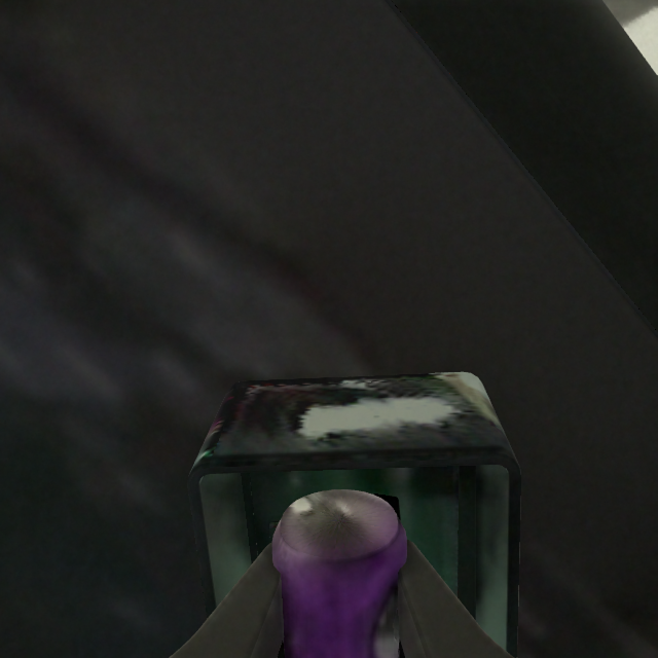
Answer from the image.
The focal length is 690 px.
Question: Looking at this photo, is pixel [549, 112] or pixel [336, 517] farther from where the picture was taken?
Answer: Pixel [549, 112]

Question: How far back from the lens is pixel [575, 588]?
Answer: Approx. 6.0 in

Question: Pixel [598, 637] is how far from the camera?
Answer: Approx. 6.1 in

Question: How far is pixel [571, 243] from me, looking through this camera?
Answer: Approx. 5.1 in

Question: What is the distance between the camera and pixel [616, 551]?
Answer: Approx. 5.9 in

